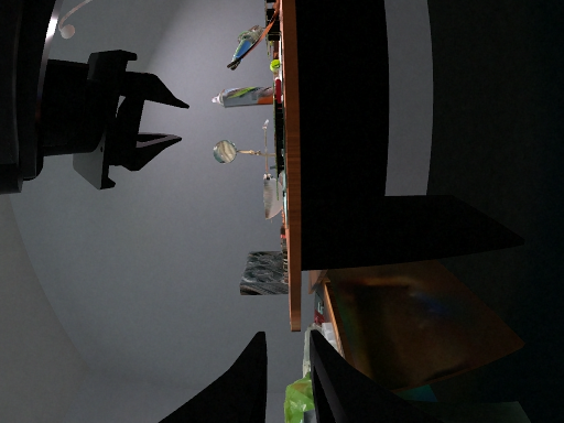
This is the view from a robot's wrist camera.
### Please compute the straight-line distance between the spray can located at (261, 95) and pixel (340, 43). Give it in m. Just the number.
0.467

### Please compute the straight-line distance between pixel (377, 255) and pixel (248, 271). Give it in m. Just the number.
0.299

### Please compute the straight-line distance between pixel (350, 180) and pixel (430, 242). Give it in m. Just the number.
0.413

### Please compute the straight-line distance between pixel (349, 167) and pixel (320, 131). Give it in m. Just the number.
0.174

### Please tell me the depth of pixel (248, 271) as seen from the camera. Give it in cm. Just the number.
54.4

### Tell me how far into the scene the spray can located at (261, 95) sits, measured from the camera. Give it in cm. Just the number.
55.6

